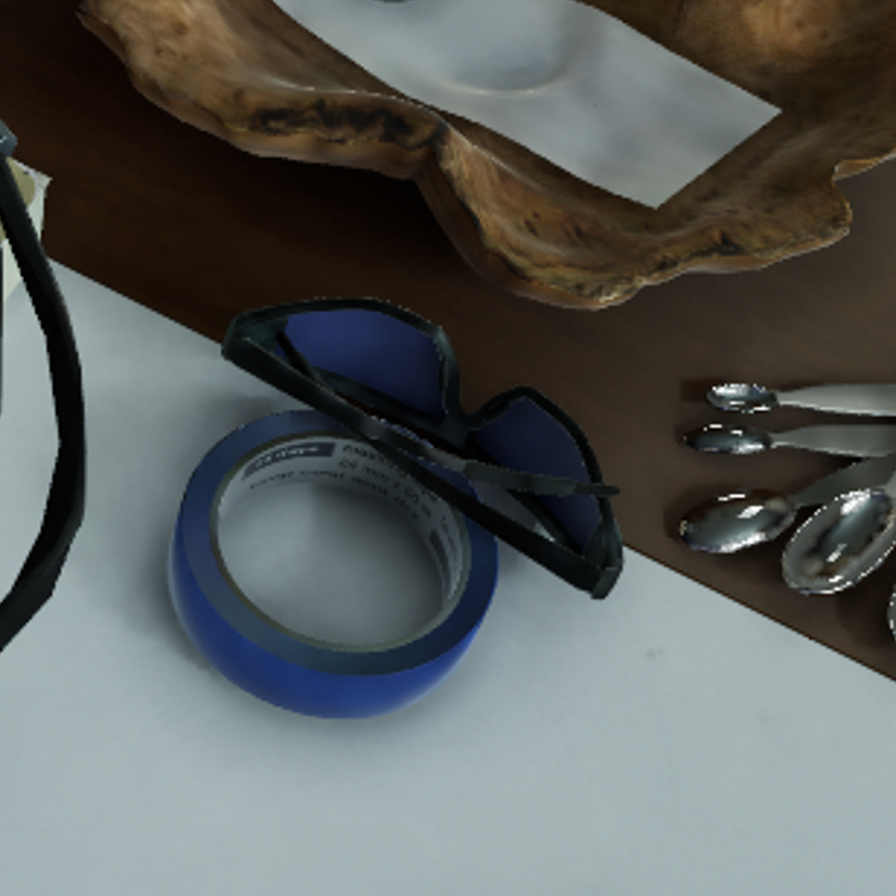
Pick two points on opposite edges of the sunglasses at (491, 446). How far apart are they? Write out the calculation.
Real size ≈ 12.3 cm
Edge pixels: (275, 305), (619, 530)
Size in pixels = √((619 - 275)² + (530 - 305)²) = 411 px
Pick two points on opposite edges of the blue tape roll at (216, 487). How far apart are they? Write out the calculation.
Real size ≈ 9.4 cm
Edge pixels: (189, 480), (451, 674)
Size in pixels = √((451 - 189)² + (674 - 480)²) = 326 px
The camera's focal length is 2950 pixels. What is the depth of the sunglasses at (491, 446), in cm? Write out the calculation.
Distance = focal length · real size / size in pixels = 2950 · 12.3 / 411 = 88.3 cm
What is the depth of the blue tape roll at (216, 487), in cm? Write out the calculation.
Distance = focal length · real size / size in pixels = 2950 · 9.4 / 326 = 85.1 cm
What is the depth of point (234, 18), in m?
0.965
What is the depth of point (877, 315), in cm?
96.8
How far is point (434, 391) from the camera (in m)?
0.904
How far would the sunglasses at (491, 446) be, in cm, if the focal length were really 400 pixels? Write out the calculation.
Distance = focal length · real size / size in pixels = 400 · 12.3 / 411 = 12.0 cm
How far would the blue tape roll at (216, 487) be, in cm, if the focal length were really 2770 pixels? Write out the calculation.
Distance = focal length · real size / size in pixels = 2770 · 9.4 / 326 = 79.9 cm
